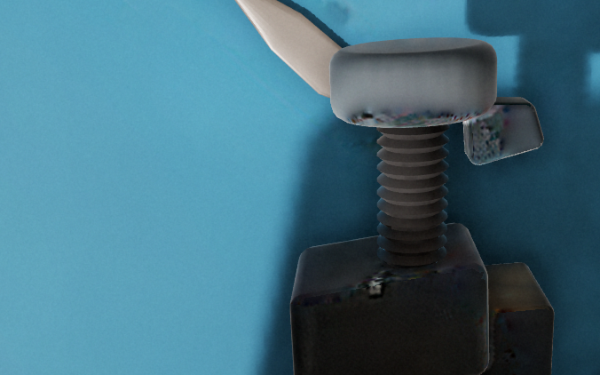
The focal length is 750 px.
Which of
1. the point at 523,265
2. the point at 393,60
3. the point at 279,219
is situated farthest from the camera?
the point at 279,219

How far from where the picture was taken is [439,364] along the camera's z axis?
0.090 m

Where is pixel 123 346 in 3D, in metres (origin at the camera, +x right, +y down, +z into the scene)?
(-0.031, 0.028, 0.133)

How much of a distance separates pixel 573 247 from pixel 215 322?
0.063m

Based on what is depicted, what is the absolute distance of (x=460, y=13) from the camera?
0.376 ft

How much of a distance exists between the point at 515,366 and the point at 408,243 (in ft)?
0.069

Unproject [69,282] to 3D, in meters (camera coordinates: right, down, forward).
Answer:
(-0.039, 0.016, 0.131)

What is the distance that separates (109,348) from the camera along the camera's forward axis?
0.134 m

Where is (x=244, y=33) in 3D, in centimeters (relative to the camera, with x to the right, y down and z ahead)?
(-0.9, -2.4, 11.8)

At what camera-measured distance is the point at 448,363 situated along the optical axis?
90mm

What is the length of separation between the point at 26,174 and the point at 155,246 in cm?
2.4

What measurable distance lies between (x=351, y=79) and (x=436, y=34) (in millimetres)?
38

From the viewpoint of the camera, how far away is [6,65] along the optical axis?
0.122m

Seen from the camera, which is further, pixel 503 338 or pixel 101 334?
pixel 101 334

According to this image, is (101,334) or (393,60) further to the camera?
(101,334)

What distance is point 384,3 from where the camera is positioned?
11.5cm

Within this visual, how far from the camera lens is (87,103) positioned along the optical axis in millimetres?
122

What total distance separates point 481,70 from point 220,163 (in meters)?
0.054

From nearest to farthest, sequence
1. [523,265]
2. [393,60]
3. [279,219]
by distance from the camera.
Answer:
[393,60] < [523,265] < [279,219]

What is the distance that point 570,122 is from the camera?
0.118 metres

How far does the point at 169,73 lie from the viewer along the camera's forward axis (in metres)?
0.120

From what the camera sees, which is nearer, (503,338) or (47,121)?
(503,338)

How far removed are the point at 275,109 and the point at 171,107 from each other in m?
0.017
